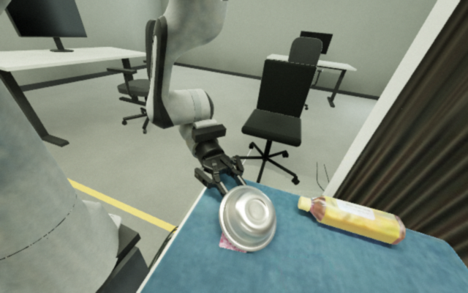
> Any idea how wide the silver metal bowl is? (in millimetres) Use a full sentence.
For the silver metal bowl, the width is 117 millimeters.
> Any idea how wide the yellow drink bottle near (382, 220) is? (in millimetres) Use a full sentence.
For the yellow drink bottle near (382, 220), the width is 61 millimeters.
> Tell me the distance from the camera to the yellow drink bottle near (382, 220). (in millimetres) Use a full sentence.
Measured from the camera, the yellow drink bottle near (382, 220) is 353 millimeters away.
